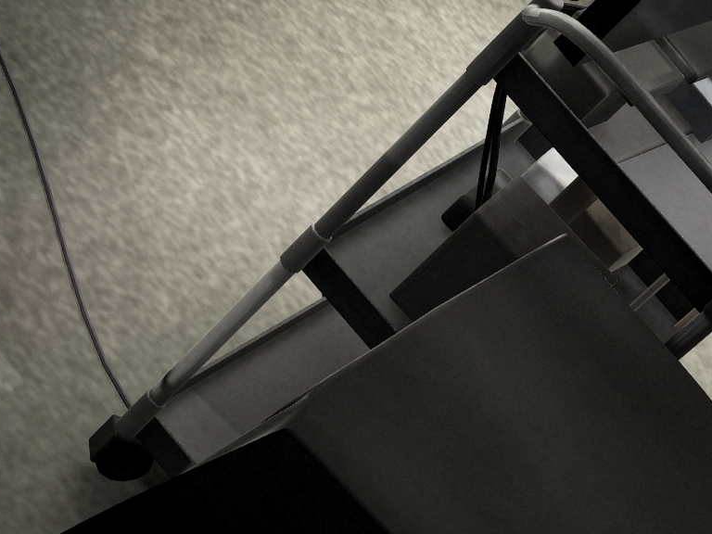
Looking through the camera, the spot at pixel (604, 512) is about 7.6 ft away.
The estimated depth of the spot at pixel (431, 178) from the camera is 10.2 ft.
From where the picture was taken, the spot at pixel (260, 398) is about 10.6 ft away.
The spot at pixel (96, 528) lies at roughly 6.8 ft from the camera.
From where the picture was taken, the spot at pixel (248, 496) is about 6.8 ft away.
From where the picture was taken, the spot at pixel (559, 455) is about 7.6 ft away.
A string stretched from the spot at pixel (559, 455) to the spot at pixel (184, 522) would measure 1.4 ft.
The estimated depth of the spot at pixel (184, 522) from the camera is 6.8 ft.
